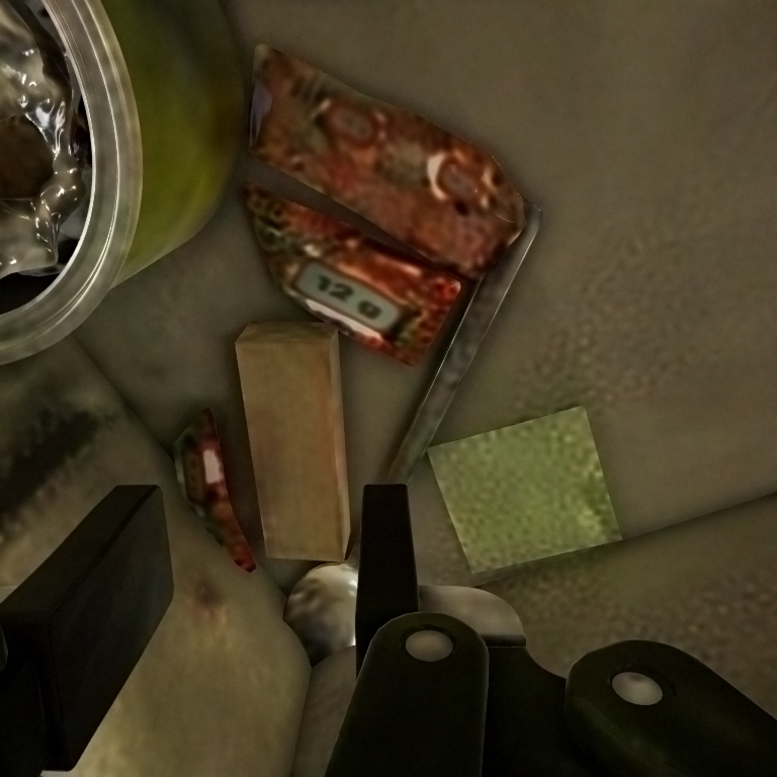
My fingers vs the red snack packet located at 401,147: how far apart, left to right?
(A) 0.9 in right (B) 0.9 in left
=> A
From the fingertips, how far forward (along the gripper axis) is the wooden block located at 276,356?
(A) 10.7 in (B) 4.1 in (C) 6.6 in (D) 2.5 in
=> D
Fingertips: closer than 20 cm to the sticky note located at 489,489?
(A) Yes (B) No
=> A
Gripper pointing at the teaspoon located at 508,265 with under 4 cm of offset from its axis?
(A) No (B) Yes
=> A
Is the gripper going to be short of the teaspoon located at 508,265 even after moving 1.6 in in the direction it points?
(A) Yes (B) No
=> A
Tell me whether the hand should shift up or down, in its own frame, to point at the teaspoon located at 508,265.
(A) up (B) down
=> A
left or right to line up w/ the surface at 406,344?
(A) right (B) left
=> A
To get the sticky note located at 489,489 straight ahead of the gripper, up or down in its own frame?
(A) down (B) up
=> A
